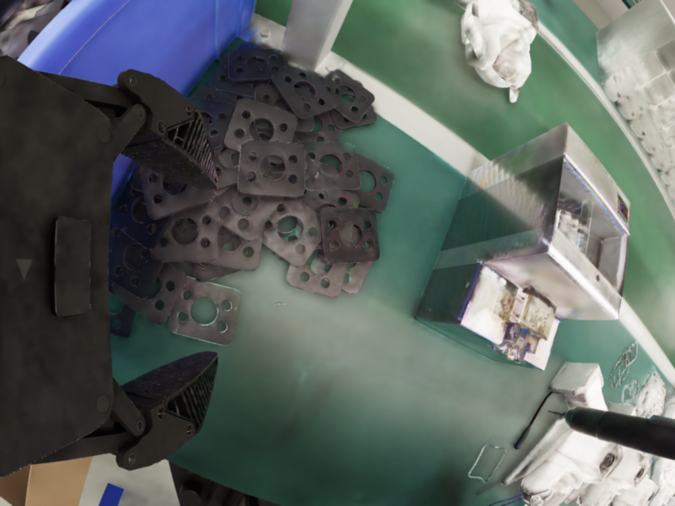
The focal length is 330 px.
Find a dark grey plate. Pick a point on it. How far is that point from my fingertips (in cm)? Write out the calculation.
Where the fingertips would meet: at (222, 270), depth ≈ 19.7 cm
Dark grey plate: at (346, 214), depth ≈ 30.4 cm
Forward = object depth - fingertip depth = 30.4 - 19.7 = 10.7 cm
Right of the fingertips ≈ 8.0 cm
Down from the fingertips ≈ -4.7 cm
Straight-line distance = sqrt(forward^2 + right^2 + down^2) = sqrt(10.7^2 + 8.0^2 + (-4.7)^2) = 14.2 cm
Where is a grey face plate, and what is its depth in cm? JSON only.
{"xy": [204, 289], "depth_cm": 27.0}
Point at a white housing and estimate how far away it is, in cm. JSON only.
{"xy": [501, 51], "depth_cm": 37.8}
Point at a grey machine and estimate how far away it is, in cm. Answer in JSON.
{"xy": [516, 299], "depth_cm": 26.7}
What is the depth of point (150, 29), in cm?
16.2
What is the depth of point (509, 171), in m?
0.285
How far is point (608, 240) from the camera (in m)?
0.266
